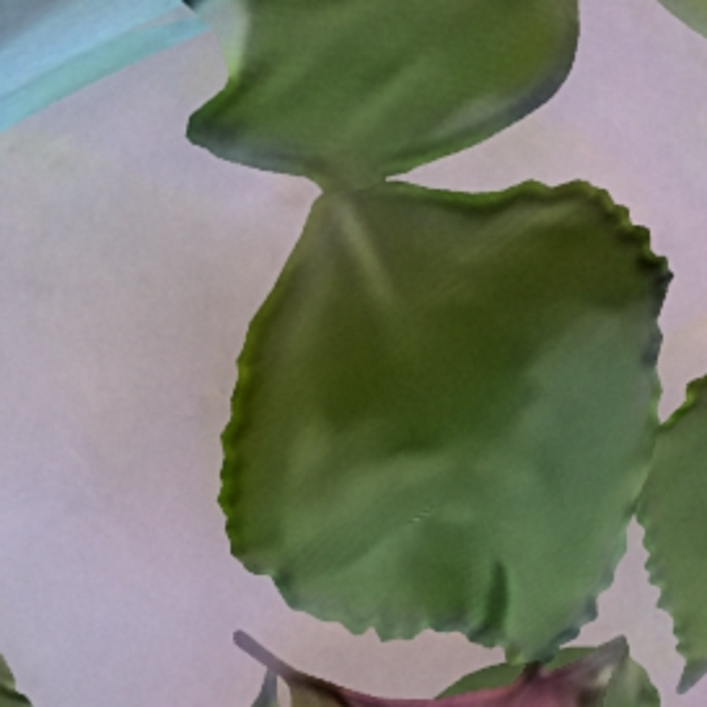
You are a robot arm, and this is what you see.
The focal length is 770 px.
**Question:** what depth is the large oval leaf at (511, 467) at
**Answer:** 109 mm

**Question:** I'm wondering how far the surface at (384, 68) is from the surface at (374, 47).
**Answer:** 3 mm

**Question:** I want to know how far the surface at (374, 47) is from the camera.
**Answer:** 92 mm

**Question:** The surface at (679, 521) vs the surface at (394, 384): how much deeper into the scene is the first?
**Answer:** 27 mm

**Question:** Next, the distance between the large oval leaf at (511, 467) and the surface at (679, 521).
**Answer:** 49 mm

